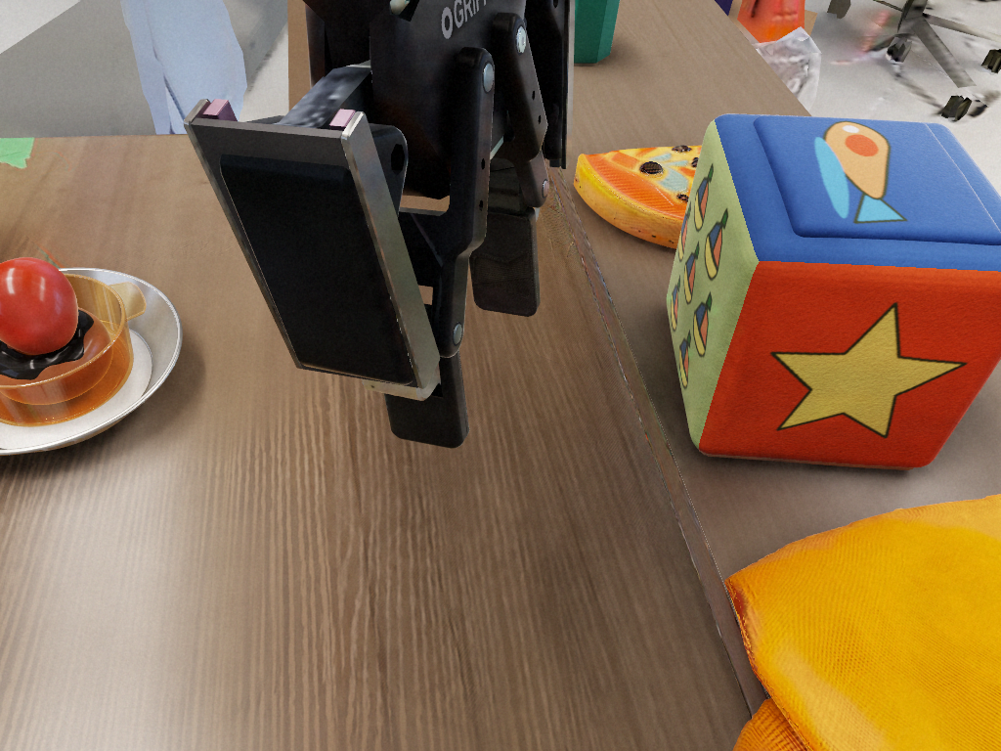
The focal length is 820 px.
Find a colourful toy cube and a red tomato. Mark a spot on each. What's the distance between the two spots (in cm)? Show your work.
Colourful toy cube: pixel (806, 344), depth ≈ 22.2 cm
Red tomato: pixel (24, 316), depth ≈ 38.5 cm
Offset in the image plane ≈ 30.8 cm
Depth offset = 38.5 - 22.2 = 16.3 cm
Distance = √(offset in the image plane² + depth offset²) = √(30.8² + 16.3²) = 34.8 cm
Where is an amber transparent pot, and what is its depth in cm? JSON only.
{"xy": [92, 387], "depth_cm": 40.7}
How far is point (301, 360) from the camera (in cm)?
18.2
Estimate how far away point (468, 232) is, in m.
0.184
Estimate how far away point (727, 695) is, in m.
0.342
